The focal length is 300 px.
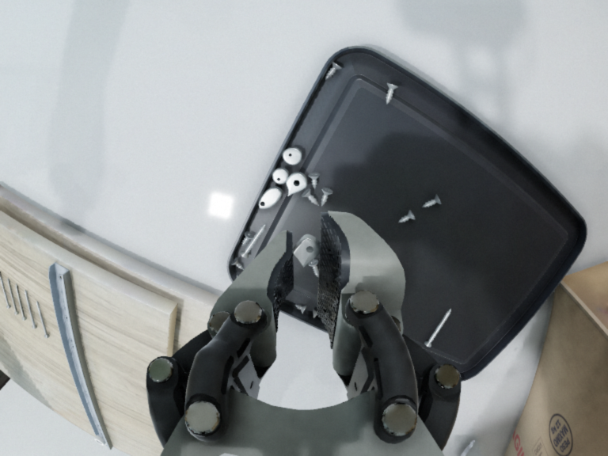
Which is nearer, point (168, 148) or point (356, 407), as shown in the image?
point (356, 407)

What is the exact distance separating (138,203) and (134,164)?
0.029 meters

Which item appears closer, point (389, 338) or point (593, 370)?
point (389, 338)

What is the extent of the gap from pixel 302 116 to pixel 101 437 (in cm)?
50.8

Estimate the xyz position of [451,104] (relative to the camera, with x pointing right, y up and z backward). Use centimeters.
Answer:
(8.3, 6.9, -14.7)

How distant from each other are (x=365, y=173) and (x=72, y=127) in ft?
0.721

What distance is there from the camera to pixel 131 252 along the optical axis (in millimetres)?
210

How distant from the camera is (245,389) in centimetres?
7.6

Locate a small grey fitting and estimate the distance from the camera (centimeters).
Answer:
[302, 245], 12.9 centimeters

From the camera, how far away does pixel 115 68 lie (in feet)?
0.525

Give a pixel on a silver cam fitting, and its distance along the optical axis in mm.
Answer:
[267,196], 174 mm

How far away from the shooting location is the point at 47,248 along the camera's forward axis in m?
0.185

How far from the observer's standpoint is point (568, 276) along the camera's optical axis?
6.90 inches

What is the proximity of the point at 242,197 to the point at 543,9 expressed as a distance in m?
0.243

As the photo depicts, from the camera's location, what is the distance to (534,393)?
0.214m

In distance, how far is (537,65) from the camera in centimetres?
13.3

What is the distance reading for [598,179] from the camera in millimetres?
151

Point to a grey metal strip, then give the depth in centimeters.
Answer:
(67, 303), 18.8 centimeters

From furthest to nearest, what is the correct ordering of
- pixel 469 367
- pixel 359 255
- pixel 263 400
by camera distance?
1. pixel 263 400
2. pixel 469 367
3. pixel 359 255

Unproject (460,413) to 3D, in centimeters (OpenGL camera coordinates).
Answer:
(16.4, -19.5, -24.6)
